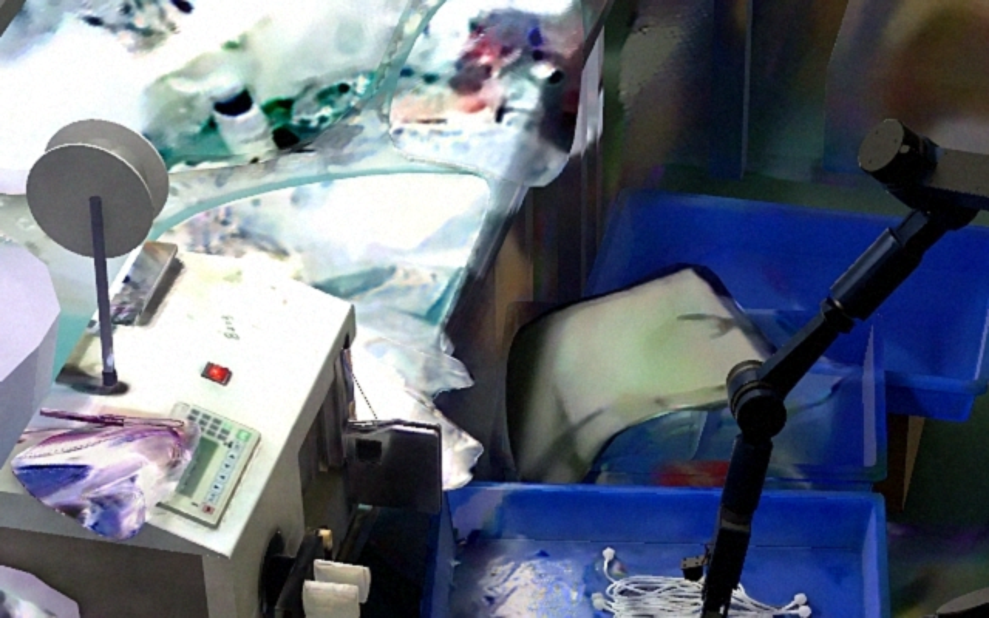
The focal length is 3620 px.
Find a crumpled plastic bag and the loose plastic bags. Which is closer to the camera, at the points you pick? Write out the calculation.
Crumpled plastic bag: pixel (139, 468), depth: about 402.3 cm
Loose plastic bags: pixel (473, 57), depth: about 546.5 cm
Depths: 402.3 < 546.5
Answer: crumpled plastic bag
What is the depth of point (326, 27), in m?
5.476
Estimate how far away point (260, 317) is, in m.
4.343
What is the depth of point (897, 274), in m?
4.451
